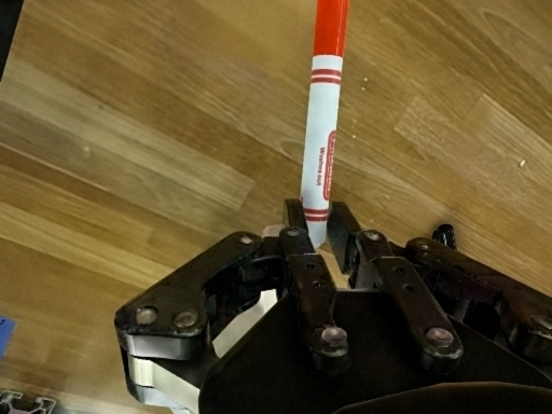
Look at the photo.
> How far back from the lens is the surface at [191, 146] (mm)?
222 mm
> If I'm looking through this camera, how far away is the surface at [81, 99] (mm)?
202 mm
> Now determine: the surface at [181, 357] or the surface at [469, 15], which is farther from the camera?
the surface at [469, 15]
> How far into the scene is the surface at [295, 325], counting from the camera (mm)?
86 mm
